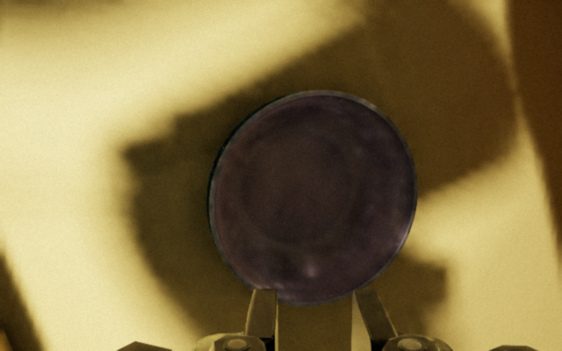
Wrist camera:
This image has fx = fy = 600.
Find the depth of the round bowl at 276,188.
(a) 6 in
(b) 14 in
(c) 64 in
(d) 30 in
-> b
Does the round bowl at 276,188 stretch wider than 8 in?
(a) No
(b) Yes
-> a
